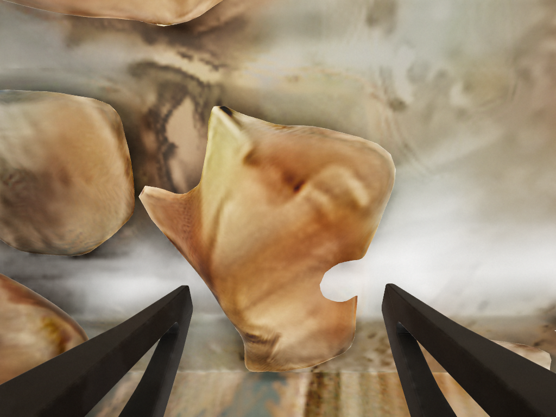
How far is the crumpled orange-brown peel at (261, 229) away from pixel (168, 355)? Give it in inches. 2.3
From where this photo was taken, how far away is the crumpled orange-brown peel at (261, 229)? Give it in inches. 3.3
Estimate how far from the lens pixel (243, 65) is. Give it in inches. 3.7
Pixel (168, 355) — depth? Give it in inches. 3.8
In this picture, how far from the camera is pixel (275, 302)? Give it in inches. 4.5
